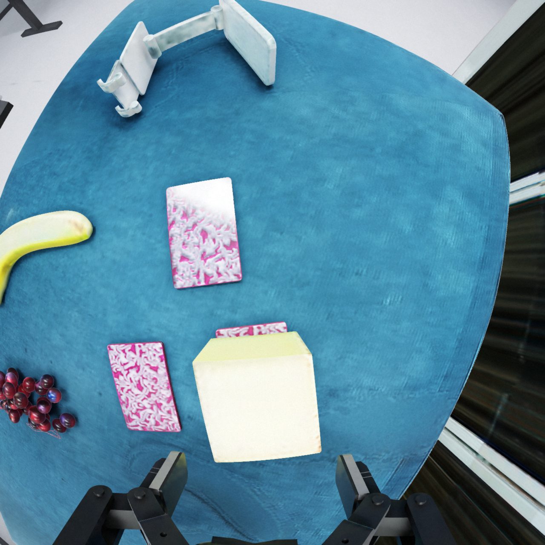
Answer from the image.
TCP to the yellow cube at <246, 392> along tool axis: 0.020 m.
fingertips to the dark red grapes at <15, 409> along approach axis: 0.056 m.
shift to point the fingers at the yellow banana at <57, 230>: Left by 0.195 m, up by 0.151 m.
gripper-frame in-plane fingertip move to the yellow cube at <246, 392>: Left by 0.009 m, up by 0.039 m.
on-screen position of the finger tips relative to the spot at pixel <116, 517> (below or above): Above.
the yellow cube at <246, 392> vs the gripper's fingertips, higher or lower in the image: Higher.
